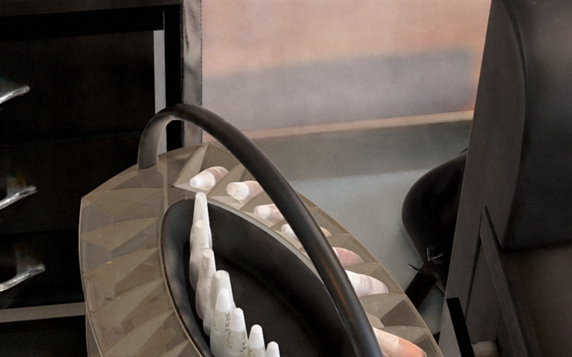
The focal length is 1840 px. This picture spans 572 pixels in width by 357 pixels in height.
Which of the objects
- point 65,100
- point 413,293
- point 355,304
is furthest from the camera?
point 413,293

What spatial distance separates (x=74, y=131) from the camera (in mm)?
1819

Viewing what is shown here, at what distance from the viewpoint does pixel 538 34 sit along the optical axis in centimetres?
191.6

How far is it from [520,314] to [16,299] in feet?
1.822

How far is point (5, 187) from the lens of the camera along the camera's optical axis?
6.090ft

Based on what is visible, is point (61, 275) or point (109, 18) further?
point (61, 275)

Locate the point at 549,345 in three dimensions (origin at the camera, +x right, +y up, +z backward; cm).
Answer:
(28.8, -18.2, -200.4)

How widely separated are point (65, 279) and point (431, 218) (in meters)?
0.686

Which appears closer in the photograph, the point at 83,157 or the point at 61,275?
the point at 83,157

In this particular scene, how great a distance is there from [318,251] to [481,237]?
2.514 feet

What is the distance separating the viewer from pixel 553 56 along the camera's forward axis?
6.259ft

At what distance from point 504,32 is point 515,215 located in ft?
0.684

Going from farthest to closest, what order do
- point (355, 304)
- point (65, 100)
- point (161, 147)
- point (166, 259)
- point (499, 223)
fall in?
point (499, 223) → point (161, 147) → point (65, 100) → point (166, 259) → point (355, 304)

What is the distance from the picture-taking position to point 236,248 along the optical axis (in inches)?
66.77

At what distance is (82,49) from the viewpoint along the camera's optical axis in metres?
1.737

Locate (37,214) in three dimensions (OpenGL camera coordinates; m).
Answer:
(-0.256, -0.037, -1.895)

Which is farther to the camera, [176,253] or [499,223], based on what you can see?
[499,223]

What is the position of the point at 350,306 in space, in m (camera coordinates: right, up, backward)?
(0.050, -0.099, -1.424)

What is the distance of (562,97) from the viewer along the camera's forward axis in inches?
75.27

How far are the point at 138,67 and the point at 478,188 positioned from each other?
0.557 m

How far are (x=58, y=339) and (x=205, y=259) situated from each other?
48.0cm

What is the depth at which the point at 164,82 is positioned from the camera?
1.792m

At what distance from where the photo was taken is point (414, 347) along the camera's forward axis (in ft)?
5.312
